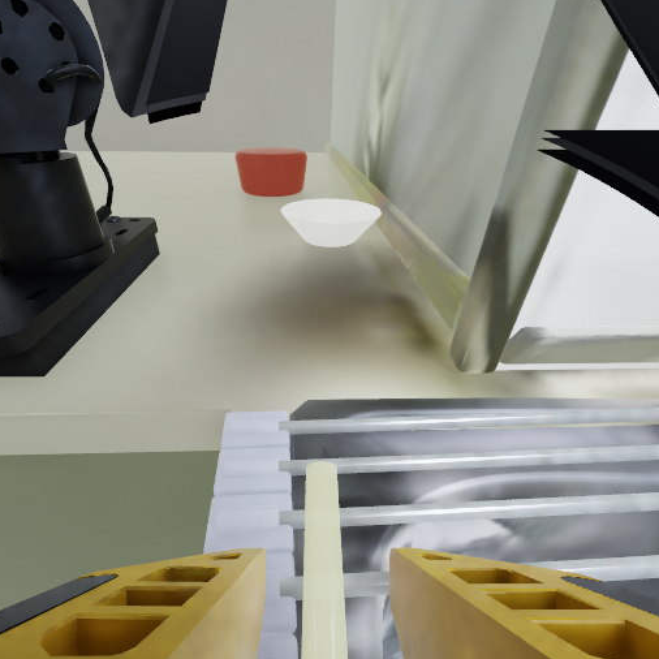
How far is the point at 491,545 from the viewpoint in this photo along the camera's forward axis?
0.500 feet

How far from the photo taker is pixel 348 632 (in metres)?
0.089

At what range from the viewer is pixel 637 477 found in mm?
141

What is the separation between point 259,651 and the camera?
0.077 m

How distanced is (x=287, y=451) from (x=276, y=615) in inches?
2.10

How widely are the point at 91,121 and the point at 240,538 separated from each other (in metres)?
0.246

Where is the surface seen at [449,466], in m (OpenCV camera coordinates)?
(0.044, 0.052, 0.129)

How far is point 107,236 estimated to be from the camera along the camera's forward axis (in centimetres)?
23.9

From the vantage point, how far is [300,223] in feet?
1.070

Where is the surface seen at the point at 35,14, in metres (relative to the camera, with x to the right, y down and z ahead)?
(-0.131, -0.138, 0.159)

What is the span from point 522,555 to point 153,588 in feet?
0.573

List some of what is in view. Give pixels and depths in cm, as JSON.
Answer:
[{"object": "red tapered cylinder", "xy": [254, 166], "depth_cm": 50.5}, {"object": "white bowl", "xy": [319, 216], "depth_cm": 39.3}]

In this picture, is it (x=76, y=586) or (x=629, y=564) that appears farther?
(x=629, y=564)

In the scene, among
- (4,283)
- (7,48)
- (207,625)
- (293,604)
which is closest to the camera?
(207,625)

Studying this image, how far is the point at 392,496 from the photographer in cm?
12.5

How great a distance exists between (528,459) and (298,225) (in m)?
0.267

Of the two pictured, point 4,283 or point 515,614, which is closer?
point 515,614

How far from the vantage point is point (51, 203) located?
19.2 centimetres
